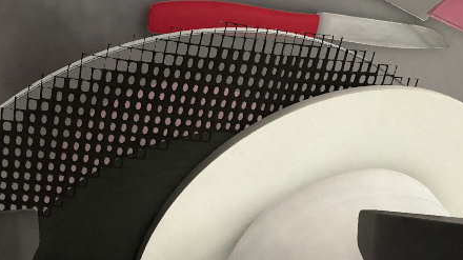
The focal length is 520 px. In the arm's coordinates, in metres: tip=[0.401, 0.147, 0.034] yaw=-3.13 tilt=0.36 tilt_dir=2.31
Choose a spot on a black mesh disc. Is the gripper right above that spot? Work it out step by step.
Black mesh disc: pixel (153, 174)
Where the gripper would land: (158, 109)
Error right in the picture ≈ -0.003 m
Error up in the picture ≈ -0.029 m
Picture right, in the arm's axes = (cos(yaw), sin(yaw)) = (cos(-3.13), sin(-3.13)) = (-1.000, -0.012)
Picture up, in the arm's axes = (-sin(yaw), cos(yaw)) = (0.012, -1.000)
Move = error right × picture right + error up × picture up = -0.003 × (-1.000, -0.012) + (-0.029) × (0.012, -1.000) = (0.003, 0.029) m
New position = tip + move = (0.401, 0.147) + (0.003, 0.029) = (0.404, 0.176) m
Length of the move = √(0.003² + 0.029²) = 0.029 m
Lined up (within 0.02 m)? 0.029 ≥ 0.02, so no
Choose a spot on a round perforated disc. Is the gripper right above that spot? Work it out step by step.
Round perforated disc: pixel (109, 61)
Where the gripper would land: (158, 109)
Error right in the picture ≈ -0.017 m
Error up in the picture ≈ 0.022 m
Picture right, in the arm's axes = (cos(yaw), sin(yaw)) = (cos(-3.13), sin(-3.13)) = (-1.000, -0.012)
Picture up, in the arm's axes = (-sin(yaw), cos(yaw)) = (0.012, -1.000)
Move = error right × picture right + error up × picture up = -0.017 × (-1.000, -0.012) + 0.022 × (0.012, -1.000) = (0.017, -0.022) m
New position = tip + move = (0.401, 0.147) + (0.017, -0.022) = (0.418, 0.125) m
Length of the move = √(0.017² + (-0.022)²) = 0.028 m
Lined up (within 0.02 m)? 0.028 ≥ 0.02, so no
